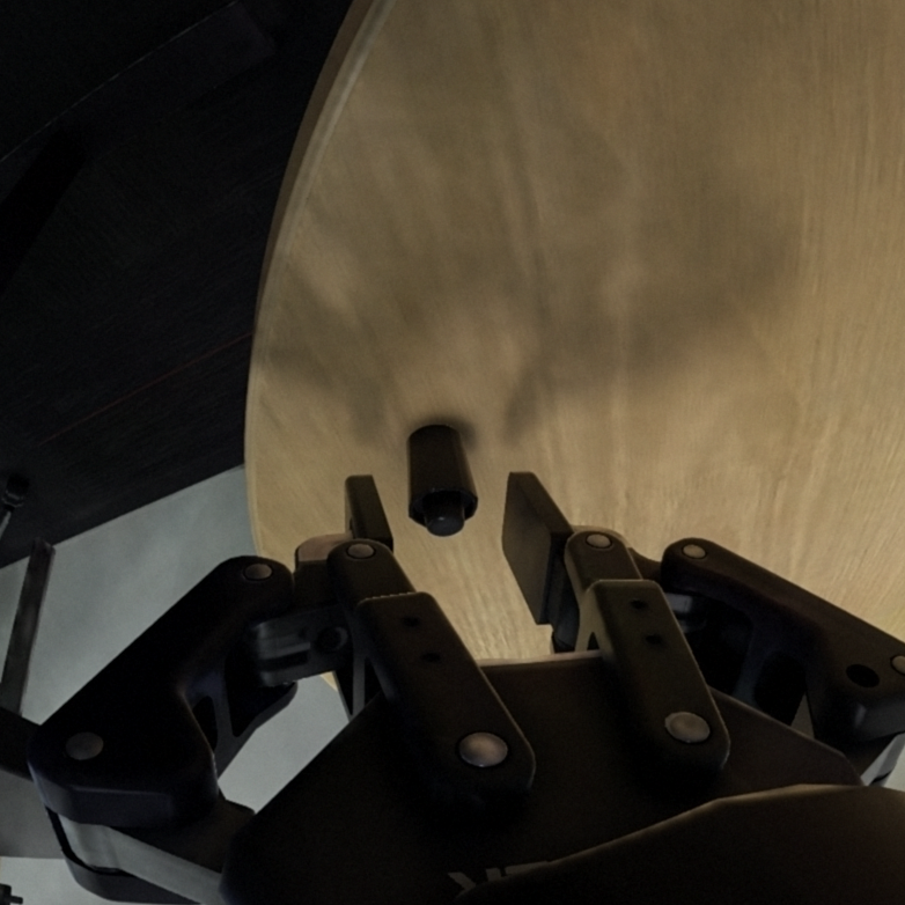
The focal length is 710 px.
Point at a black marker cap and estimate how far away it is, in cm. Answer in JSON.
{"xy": [442, 472], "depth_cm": 17.6}
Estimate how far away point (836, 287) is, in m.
0.152
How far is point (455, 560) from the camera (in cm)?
24.3
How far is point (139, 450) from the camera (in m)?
1.225
